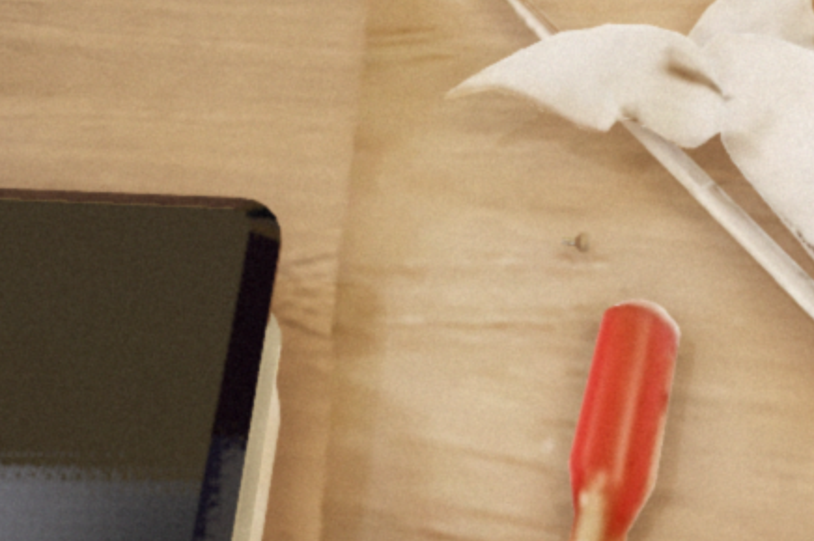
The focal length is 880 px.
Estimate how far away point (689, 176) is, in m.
0.19
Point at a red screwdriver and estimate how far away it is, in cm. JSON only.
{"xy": [605, 452], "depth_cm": 15.3}
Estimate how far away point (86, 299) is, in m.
0.15
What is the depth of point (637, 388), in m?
0.16
